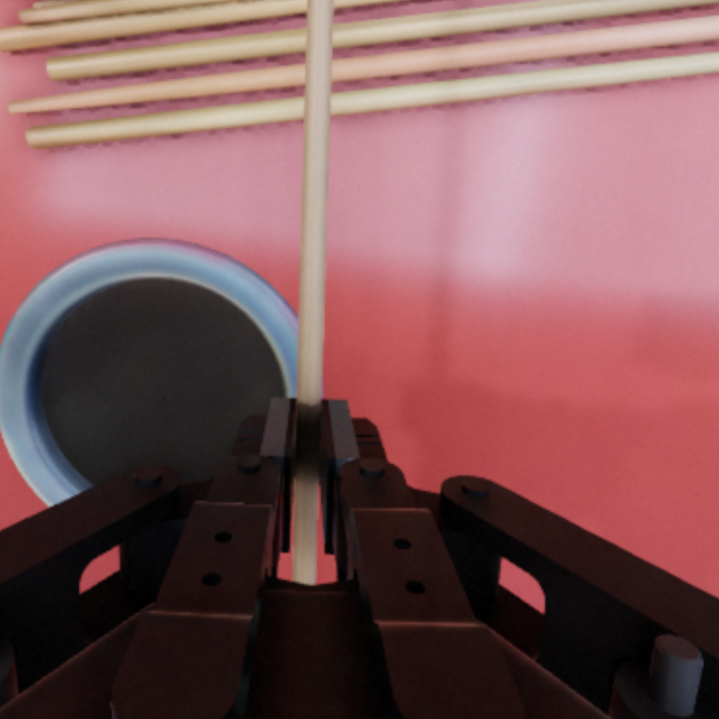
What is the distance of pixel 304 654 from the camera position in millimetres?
74

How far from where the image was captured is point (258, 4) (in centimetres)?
17.3

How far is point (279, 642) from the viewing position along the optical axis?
2.96 inches

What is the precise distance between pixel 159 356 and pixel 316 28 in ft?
0.444

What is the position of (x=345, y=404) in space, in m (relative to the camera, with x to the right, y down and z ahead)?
(-0.006, 0.010, 0.152)

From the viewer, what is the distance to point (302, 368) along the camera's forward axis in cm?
15.0

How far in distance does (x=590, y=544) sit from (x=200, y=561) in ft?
0.198

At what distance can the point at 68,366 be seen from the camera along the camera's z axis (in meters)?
0.215

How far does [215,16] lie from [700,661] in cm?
19.3

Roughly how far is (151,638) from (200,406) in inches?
6.64

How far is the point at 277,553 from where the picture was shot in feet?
0.387

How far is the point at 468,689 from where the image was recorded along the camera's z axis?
61 millimetres

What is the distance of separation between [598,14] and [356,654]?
7.79 inches

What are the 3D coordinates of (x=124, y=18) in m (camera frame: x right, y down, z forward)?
(-0.077, -0.110, 0.169)

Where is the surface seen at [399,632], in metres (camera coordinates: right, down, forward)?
(0.003, 0.028, 0.067)

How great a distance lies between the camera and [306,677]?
2.79 inches

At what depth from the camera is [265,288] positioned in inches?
8.13
